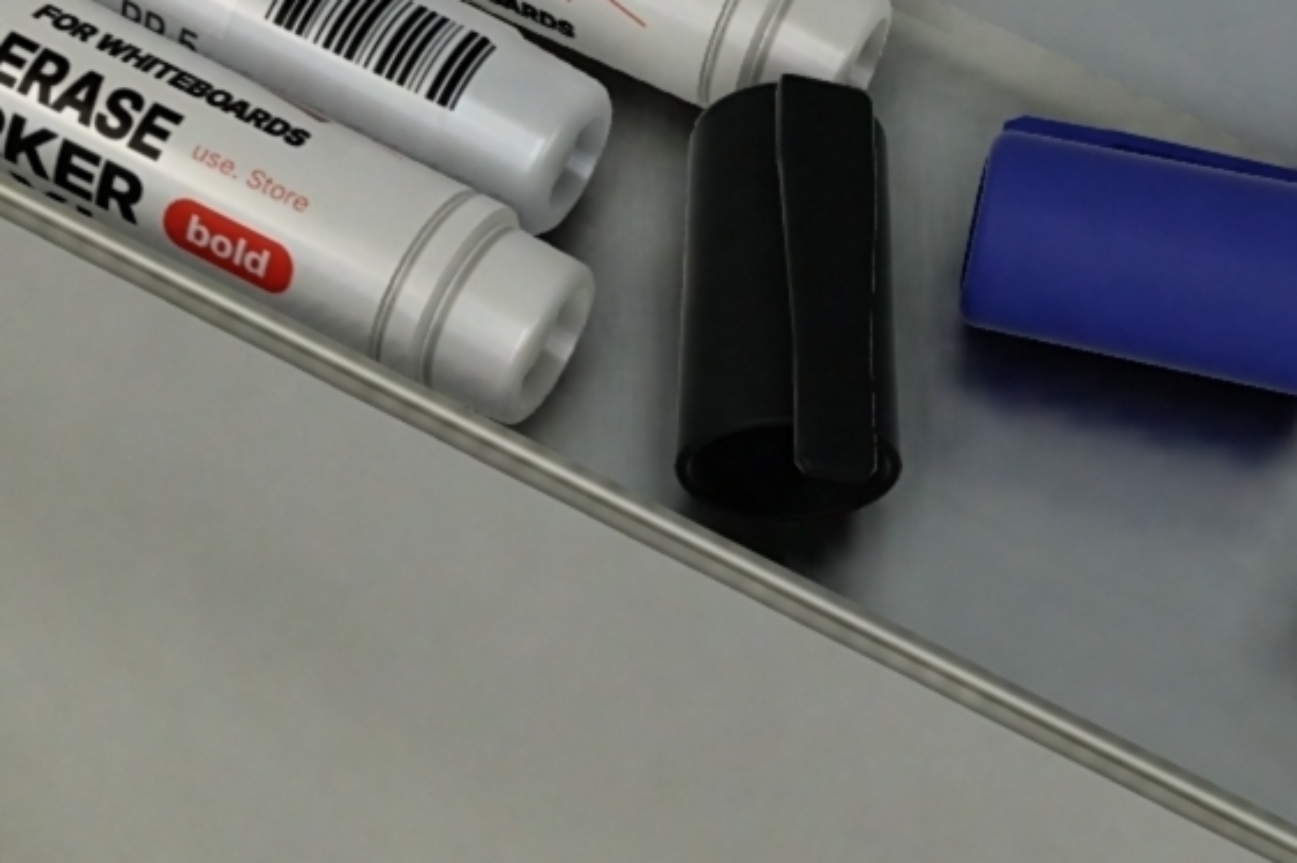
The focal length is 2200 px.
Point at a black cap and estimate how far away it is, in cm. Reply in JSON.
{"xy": [804, 451], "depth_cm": 14.9}
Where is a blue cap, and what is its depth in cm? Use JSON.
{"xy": [1076, 213], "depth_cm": 16.5}
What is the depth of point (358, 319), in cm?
15.7
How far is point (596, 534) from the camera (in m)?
0.307
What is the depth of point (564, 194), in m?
0.175
